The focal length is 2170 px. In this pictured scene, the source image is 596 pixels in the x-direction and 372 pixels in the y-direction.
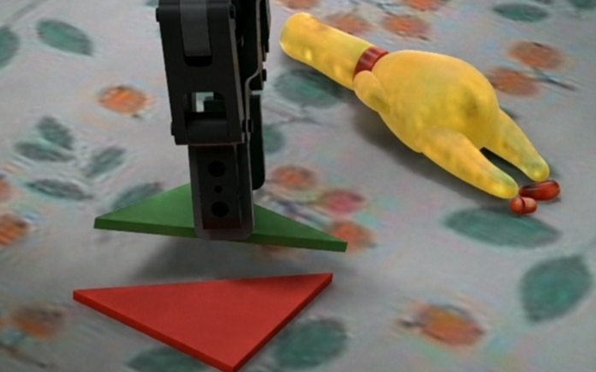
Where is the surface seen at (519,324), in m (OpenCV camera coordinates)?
(0.085, 0.053, 0.828)

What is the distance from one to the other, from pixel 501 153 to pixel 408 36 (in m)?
0.105

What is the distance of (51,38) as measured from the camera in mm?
961

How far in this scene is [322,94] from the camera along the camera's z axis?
3.105 feet

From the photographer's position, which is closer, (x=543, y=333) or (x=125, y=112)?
(x=543, y=333)

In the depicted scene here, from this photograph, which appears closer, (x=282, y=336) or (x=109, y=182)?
(x=282, y=336)

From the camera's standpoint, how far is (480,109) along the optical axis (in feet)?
2.962

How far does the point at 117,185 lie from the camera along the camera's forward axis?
875mm

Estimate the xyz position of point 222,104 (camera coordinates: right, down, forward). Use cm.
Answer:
(-2.9, -3.2, 84.5)

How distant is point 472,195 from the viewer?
35.24 inches

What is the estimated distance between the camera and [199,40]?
745mm

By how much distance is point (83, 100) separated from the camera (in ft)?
3.028

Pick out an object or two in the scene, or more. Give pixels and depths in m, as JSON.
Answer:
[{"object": "yellow rubber chicken", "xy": [442, 105], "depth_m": 0.899}]

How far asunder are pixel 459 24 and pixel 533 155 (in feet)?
0.410

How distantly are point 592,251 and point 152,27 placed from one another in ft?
0.764

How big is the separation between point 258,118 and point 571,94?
0.184m

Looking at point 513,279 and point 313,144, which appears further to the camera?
point 313,144

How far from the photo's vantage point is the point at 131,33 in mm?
971
